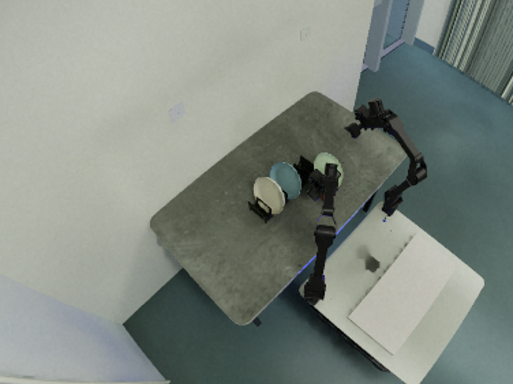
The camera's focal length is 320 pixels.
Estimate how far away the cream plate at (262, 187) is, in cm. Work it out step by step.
True size ~ 20.1 cm
Opposite edges: (260, 177), (278, 213)
Apparent size = sqrt((278 - 260)**2 + (213 - 177)**2) = 40 px
Distance = focal length * true size / apparent size = 320 * 20.1 / 40 = 160.8 cm
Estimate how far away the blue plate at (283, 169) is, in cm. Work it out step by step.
True size ~ 19.9 cm
Opposite edges: (274, 163), (300, 193)
Apparent size = sqrt((300 - 274)**2 + (193 - 163)**2) = 40 px
Distance = focal length * true size / apparent size = 320 * 19.9 / 40 = 159.2 cm
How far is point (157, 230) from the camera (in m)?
1.562
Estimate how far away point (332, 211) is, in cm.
120.2
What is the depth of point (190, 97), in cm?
130.8
